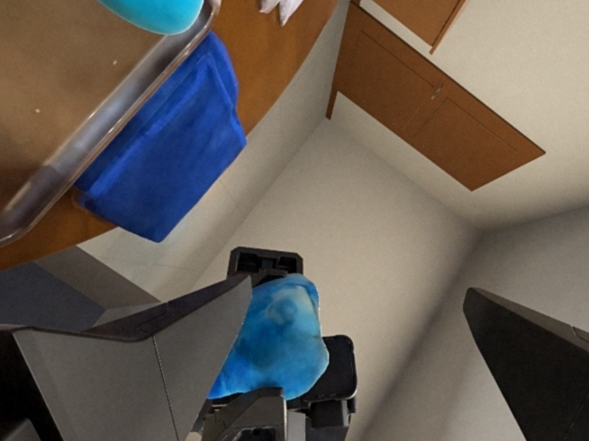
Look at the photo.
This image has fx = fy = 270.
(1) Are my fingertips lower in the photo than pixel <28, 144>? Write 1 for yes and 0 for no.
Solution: 1.
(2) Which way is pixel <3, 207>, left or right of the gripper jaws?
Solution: Left.
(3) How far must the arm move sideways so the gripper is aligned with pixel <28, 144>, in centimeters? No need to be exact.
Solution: Left 16 cm.
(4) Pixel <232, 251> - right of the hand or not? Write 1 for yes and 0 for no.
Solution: 0
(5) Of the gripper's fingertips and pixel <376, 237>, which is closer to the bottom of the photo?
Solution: The gripper's fingertips.
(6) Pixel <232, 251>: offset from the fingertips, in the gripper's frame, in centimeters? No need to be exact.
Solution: Left 10 cm, down 3 cm and forward 11 cm.
